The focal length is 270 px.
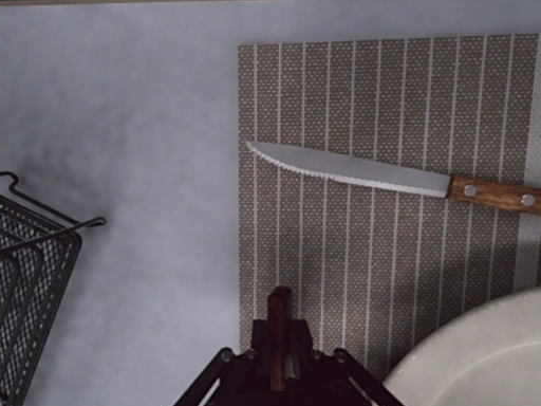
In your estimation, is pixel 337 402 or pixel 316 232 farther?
pixel 316 232

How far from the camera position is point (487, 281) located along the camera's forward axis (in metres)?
0.15

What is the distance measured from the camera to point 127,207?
0.16 metres

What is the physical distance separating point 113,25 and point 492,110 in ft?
0.69

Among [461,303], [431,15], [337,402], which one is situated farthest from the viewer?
[461,303]

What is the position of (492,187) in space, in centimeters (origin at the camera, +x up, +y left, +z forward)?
(0.8, -11.1, 13.7)

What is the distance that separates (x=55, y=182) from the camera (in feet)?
0.52

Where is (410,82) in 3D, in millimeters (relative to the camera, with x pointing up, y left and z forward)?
(64, -74, 139)

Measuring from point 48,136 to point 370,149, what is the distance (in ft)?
0.62

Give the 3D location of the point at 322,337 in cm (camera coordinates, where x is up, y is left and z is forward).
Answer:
(-7.9, -3.1, 16.5)

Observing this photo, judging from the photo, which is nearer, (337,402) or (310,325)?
(337,402)

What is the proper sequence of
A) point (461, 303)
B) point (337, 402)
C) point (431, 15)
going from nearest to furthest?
point (337, 402) → point (431, 15) → point (461, 303)

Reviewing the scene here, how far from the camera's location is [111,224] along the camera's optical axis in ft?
0.53

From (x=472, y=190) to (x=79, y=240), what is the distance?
19.9cm

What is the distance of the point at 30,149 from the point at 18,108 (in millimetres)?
25

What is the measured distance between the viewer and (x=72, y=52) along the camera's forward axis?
145 millimetres

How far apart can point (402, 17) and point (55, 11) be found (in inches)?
7.62

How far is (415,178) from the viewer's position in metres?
0.14

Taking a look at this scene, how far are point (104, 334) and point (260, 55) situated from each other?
197mm

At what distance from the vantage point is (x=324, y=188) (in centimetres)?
15.0

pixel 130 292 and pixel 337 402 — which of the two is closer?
pixel 337 402

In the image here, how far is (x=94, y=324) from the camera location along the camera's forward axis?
0.17 m

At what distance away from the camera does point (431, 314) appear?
15.9 centimetres
